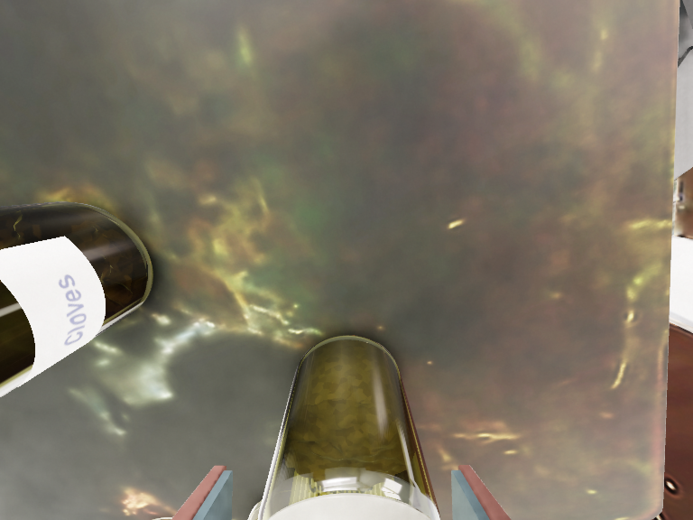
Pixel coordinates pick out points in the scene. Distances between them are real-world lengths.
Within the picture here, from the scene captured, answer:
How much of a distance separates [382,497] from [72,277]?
15.5 centimetres

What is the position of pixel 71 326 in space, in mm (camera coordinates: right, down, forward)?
(-122, 30, 112)

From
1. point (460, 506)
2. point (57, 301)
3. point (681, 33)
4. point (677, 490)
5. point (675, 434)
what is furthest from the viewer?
point (675, 434)

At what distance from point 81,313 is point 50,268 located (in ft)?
0.077

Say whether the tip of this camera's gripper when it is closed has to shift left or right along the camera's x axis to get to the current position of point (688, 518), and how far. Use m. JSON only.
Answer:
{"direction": "right", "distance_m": 0.456}

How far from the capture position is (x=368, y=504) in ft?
0.275

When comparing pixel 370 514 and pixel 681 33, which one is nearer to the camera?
pixel 370 514

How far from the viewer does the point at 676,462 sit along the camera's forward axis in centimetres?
38.1

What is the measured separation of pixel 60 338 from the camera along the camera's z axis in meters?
0.108

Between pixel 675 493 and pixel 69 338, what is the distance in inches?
27.71

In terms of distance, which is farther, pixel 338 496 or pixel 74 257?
pixel 74 257

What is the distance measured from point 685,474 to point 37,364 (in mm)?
731

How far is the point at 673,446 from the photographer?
39.8 centimetres

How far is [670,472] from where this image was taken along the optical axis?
37.4 cm

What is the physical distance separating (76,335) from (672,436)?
2.503 ft

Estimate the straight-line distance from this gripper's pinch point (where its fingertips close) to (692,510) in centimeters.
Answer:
58.2

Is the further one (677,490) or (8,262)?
(677,490)

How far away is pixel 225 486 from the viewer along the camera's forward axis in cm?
8.2

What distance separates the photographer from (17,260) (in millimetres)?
96

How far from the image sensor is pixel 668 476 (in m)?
0.372

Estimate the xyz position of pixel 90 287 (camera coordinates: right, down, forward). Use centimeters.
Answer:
(-12.1, 1.3, 11.8)

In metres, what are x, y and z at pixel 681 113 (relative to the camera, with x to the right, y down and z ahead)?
(0.578, -0.253, 0.431)

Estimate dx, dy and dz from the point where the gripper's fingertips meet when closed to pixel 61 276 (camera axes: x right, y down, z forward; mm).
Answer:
(-121, -77, 7)

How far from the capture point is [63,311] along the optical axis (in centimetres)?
10.7

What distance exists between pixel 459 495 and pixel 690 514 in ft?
1.835

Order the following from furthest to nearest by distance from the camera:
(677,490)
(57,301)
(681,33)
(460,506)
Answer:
(681,33) → (677,490) → (57,301) → (460,506)

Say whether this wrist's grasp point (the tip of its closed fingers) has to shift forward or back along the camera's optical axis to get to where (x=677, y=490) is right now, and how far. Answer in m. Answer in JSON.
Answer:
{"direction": "forward", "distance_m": 0.256}
